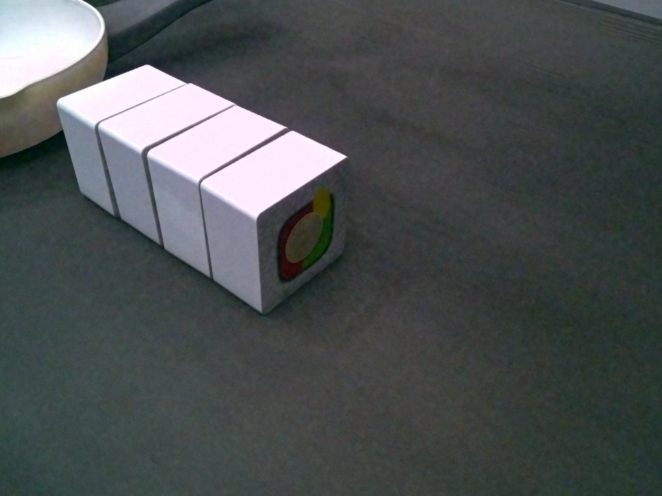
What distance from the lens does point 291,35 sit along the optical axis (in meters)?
0.33

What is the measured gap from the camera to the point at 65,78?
22.1 centimetres

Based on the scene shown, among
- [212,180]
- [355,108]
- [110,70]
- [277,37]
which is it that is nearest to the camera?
[212,180]

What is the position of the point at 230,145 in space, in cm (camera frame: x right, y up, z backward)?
(-2.9, 2.9, -17.7)

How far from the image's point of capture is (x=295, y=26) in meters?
0.34

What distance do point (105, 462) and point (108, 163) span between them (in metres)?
0.09

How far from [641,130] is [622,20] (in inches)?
5.05

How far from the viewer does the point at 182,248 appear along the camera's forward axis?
0.19m

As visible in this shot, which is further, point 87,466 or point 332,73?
point 332,73

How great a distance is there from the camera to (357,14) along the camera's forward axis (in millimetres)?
357

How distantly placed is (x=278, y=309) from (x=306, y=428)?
40 millimetres

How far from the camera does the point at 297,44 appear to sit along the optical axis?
0.32 meters

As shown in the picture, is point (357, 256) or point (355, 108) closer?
point (357, 256)

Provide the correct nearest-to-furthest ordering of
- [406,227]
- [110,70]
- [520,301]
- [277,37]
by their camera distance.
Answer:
[520,301] → [406,227] → [110,70] → [277,37]

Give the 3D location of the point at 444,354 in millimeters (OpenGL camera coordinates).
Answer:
(31, -29, -170)

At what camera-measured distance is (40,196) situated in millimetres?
218

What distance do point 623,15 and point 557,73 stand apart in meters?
0.10

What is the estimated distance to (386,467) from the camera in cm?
14.4

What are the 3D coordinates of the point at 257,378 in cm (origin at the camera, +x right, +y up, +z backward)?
(-1.9, -3.4, -16.2)

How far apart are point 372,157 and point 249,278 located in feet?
0.30

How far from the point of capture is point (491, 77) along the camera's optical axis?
30.1 cm

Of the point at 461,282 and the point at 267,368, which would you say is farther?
the point at 461,282
